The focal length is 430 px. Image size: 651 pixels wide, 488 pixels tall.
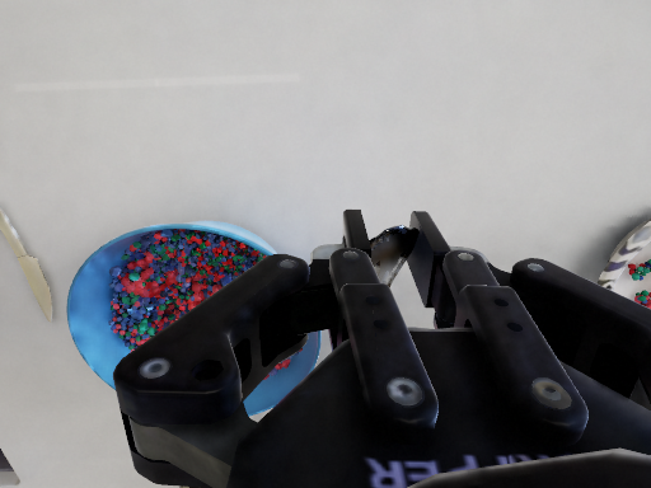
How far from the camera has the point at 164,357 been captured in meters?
0.08

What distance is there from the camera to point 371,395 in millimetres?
73

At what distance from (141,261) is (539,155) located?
0.30 meters

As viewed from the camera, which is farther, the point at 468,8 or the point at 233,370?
the point at 468,8

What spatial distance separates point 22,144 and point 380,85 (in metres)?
0.25

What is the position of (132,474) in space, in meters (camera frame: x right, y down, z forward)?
(-0.215, 0.257, 0.483)

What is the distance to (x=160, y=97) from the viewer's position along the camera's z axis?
0.29 meters

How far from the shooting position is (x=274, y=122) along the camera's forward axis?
0.30 metres

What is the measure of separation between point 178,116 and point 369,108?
5.12 inches

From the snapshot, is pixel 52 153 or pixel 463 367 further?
pixel 52 153

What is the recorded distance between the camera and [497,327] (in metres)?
0.09

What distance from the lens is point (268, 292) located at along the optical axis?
10.8cm

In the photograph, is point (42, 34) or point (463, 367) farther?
point (42, 34)

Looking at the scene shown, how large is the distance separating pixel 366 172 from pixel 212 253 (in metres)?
0.12

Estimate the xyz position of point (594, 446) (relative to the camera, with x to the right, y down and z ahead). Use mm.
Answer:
(44, 34, 72)

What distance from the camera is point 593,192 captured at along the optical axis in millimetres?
323

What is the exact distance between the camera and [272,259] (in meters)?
0.12
